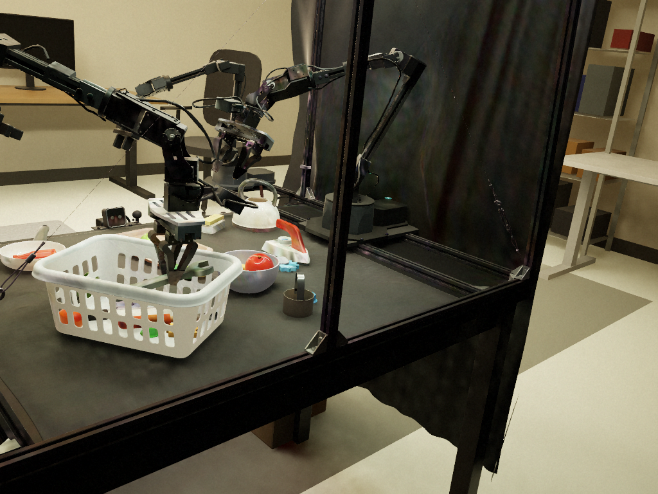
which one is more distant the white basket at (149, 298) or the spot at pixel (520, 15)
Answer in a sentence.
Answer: Ranking the white basket at (149, 298) and the spot at pixel (520, 15) by depth, the farther comes out as the spot at pixel (520, 15).
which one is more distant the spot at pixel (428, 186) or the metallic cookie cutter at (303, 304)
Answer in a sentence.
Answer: Ranking the spot at pixel (428, 186) and the metallic cookie cutter at (303, 304) by depth, the farther comes out as the spot at pixel (428, 186).
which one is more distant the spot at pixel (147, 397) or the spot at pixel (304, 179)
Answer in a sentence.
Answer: Ranking the spot at pixel (147, 397) and the spot at pixel (304, 179) by depth, the farther comes out as the spot at pixel (304, 179).
